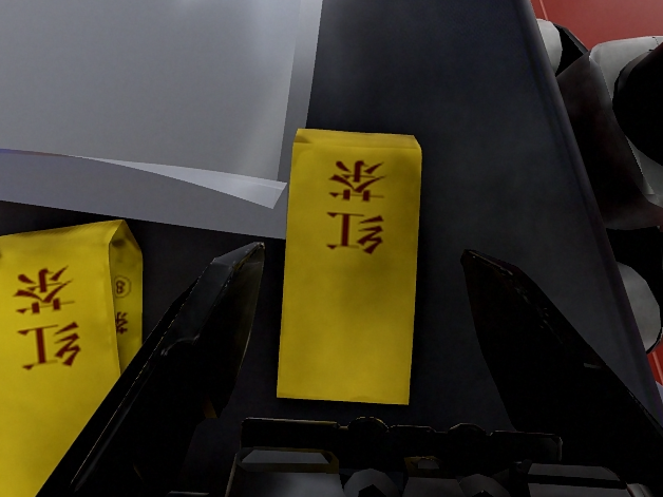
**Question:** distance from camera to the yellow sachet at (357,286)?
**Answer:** Approx. 5.3in

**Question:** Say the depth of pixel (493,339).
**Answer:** Approx. 3.3in

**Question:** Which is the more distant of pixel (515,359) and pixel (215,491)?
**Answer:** Pixel (215,491)

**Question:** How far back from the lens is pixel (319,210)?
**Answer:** Approx. 5.3in

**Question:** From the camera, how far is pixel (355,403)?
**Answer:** Approx. 5.3in

